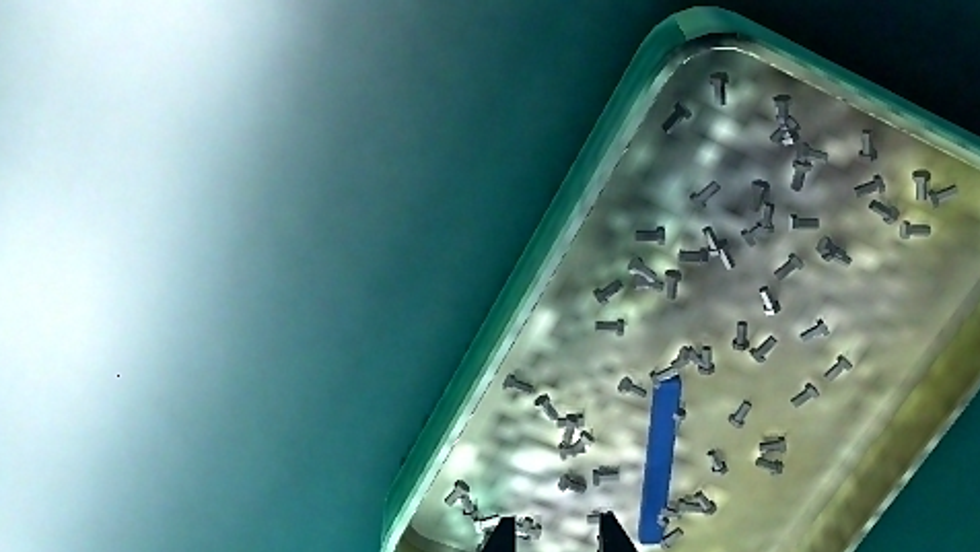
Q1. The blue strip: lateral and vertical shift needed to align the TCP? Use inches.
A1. 0.5 inches to the right / 0.8 inches down

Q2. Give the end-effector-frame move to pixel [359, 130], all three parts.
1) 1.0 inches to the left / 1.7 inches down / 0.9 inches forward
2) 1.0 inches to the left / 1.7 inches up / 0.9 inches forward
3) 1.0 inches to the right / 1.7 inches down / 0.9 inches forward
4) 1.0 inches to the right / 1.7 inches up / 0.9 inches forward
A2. 2

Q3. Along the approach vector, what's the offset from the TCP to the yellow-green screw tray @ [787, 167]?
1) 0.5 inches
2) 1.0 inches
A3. 2

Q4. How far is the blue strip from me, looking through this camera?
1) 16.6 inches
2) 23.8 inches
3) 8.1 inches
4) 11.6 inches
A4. 3

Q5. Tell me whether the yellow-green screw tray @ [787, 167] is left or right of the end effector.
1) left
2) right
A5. 2

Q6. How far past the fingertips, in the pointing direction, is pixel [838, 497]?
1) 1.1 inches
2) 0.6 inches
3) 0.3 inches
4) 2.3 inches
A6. 1

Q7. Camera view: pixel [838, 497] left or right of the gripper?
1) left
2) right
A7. 2

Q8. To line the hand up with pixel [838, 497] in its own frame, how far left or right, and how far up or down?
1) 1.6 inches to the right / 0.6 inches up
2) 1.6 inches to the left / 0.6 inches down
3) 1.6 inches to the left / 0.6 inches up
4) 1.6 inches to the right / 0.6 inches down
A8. 4

